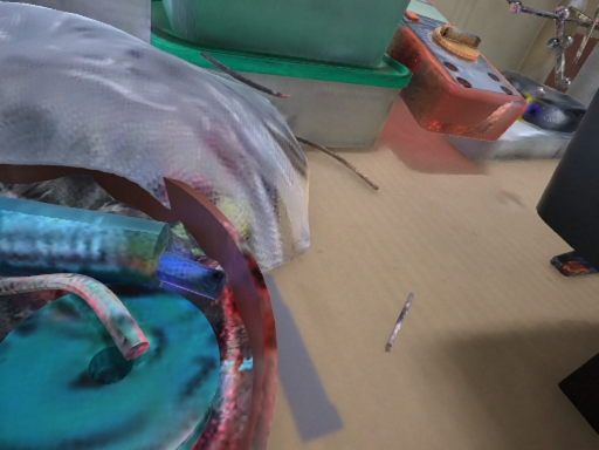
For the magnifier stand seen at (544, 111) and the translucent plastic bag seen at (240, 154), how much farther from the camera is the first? 20.2 cm
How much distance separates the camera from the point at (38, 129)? 11.4 cm
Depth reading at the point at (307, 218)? 19.5 cm
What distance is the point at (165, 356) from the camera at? 7.7 cm
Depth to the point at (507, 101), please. 25.8 cm
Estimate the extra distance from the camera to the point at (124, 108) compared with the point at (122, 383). 4.3 cm
